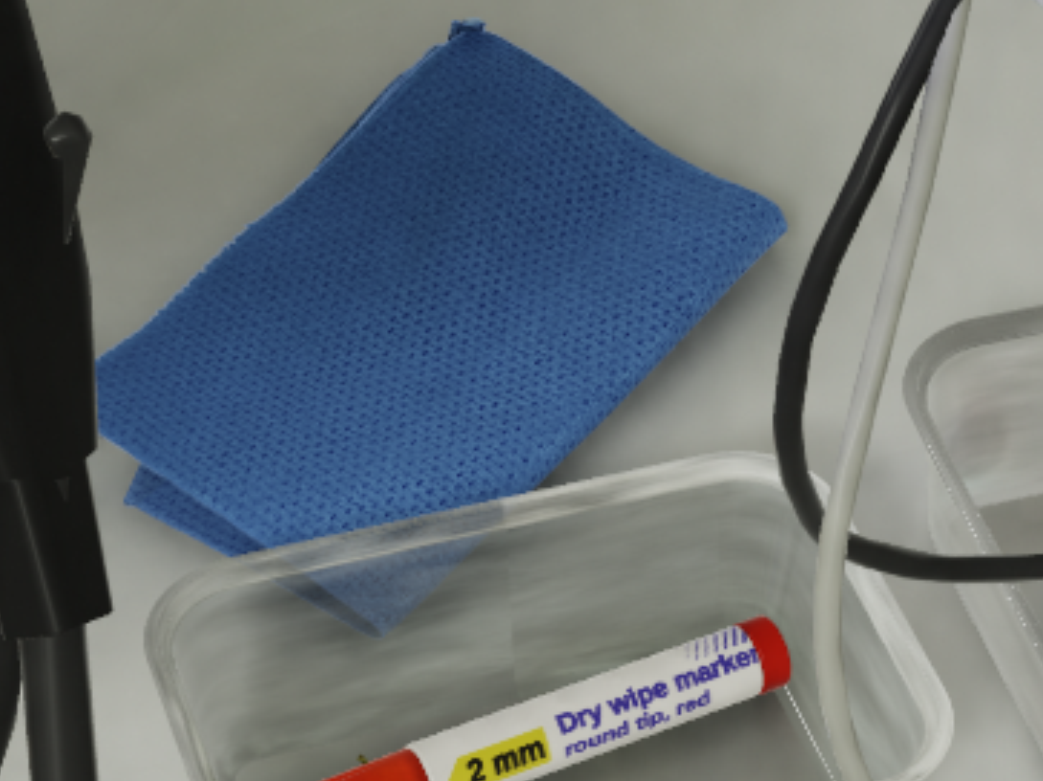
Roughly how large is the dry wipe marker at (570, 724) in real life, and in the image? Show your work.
Actual span ≈ 9.8 cm
Edge pixels: (428, 777), (786, 644)
Span in pixels = √((786 - 428)² + (777 - 644)²) = 382 px
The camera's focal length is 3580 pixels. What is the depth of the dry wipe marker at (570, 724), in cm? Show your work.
Distance = focal length · actual span / span in pixels = 3580 · 9.8 / 382 = 91.8 cm
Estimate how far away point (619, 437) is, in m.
0.968
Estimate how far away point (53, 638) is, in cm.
33.6
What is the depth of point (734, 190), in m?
1.016
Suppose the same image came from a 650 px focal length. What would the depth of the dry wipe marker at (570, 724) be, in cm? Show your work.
Distance = focal length · actual span / span in pixels = 650 · 9.8 / 382 = 16.7 cm
